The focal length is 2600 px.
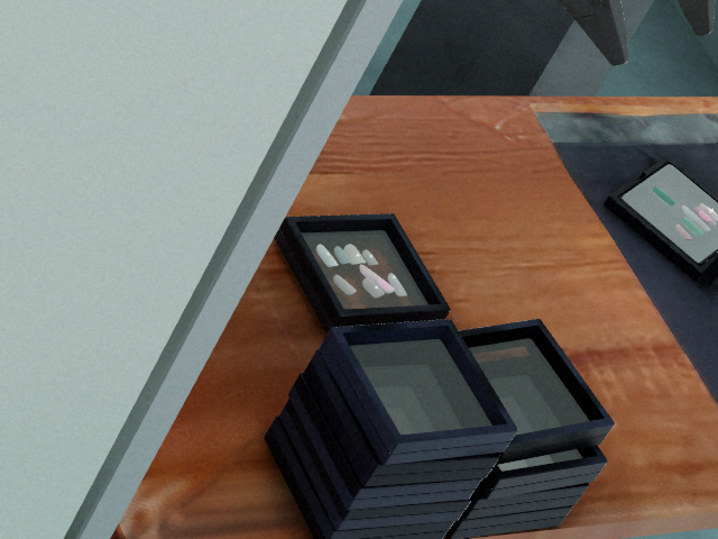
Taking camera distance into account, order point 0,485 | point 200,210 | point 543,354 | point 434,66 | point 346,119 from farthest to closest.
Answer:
1. point 434,66
2. point 346,119
3. point 543,354
4. point 0,485
5. point 200,210

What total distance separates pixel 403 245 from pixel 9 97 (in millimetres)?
649

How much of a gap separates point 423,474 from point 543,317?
29.8 cm

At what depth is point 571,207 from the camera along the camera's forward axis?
1.887 m

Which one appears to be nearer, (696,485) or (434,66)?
(696,485)

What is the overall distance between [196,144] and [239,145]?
24mm

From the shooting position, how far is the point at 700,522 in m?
1.709

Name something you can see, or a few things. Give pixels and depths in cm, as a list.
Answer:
- black display box (646, 204): 190.8 cm
- black rectangular box (479, 524): 158.4 cm

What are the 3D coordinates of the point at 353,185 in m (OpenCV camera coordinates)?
(-0.004, -0.058, 1.797)

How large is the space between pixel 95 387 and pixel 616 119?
78.2 centimetres

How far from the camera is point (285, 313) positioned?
1670 mm

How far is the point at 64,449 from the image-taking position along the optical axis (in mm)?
1335

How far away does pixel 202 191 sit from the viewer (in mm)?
1226

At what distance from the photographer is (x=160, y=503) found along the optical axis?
1.505 m

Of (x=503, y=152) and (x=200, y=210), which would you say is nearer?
(x=200, y=210)

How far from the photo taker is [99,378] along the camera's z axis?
4.272 ft

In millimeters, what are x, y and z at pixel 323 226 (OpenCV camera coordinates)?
(-23, -29, 1723)

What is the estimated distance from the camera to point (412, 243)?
1778 millimetres
